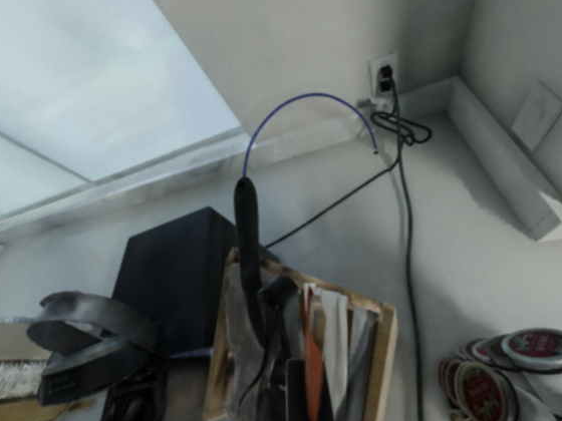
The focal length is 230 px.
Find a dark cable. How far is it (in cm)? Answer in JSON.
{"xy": [416, 331], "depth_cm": 44.5}
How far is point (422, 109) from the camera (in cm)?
70.5
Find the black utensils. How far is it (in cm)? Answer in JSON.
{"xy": [283, 289], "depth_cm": 18.0}
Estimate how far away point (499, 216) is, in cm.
51.4
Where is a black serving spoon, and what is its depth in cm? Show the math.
Position in the image: (247, 190)
Opposite edges: (243, 176), (256, 338)
Apparent size = sqrt((256 - 243)**2 + (338 - 176)**2) = 163 px
True size ~ 16.1 cm
Depth = focal length * true size / apparent size = 230 * 16.1 / 163 = 22.7 cm
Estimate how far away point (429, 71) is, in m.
0.630
